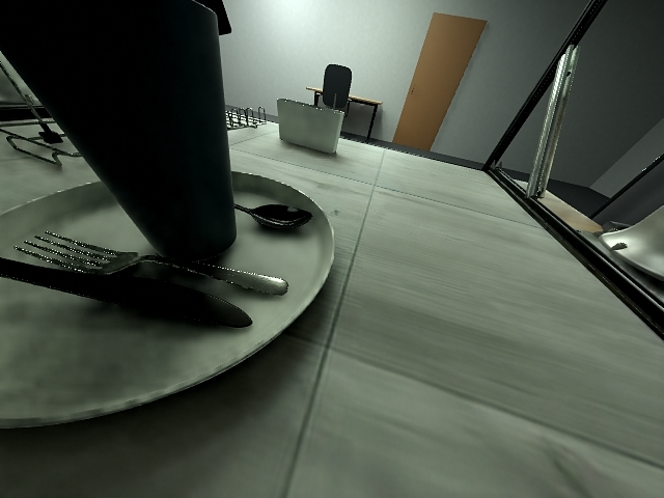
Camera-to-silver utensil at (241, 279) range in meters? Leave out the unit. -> 0.149
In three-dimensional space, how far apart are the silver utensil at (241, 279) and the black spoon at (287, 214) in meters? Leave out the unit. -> 0.103
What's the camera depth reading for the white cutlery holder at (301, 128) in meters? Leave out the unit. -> 0.454
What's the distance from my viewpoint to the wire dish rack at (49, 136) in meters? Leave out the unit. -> 0.276
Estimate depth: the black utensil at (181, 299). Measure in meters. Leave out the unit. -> 0.129
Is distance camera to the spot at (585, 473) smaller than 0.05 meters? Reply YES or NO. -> NO
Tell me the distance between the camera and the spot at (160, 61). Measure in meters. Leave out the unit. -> 0.083
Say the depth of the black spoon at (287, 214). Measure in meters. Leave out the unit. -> 0.227
